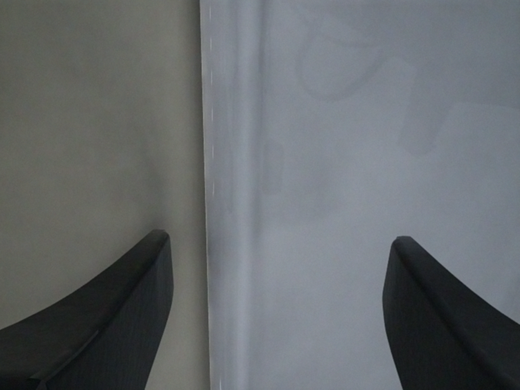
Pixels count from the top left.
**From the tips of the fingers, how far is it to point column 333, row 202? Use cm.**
3.8 centimetres

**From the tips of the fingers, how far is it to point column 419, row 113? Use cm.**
7.3 centimetres

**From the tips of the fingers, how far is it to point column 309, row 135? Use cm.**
4.0 centimetres

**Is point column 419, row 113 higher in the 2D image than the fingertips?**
yes

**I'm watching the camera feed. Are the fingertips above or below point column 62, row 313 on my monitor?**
above

